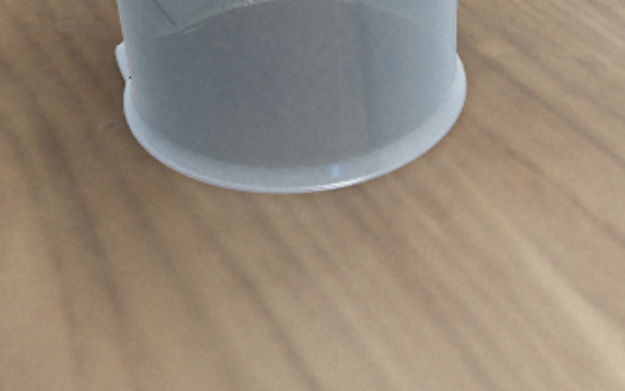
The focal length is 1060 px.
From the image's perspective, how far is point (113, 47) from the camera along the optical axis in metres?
0.256

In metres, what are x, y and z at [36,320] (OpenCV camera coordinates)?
(-0.048, 0.022, 0.190)

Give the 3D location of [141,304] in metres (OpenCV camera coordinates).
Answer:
(-0.030, 0.019, 0.192)

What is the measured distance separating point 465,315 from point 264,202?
0.159ft

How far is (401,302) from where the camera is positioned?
0.188 m

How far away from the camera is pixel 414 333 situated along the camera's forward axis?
18.2 cm

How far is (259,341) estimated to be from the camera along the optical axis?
183mm

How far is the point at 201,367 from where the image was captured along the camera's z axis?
180mm

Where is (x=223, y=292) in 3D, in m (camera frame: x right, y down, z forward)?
(-0.016, 0.017, 0.193)

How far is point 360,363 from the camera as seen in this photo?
0.585 feet

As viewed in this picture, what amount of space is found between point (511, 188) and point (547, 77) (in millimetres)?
40

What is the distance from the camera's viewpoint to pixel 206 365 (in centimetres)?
18.0

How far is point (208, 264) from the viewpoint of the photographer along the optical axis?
198 millimetres

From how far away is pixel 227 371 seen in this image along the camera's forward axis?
0.587 ft
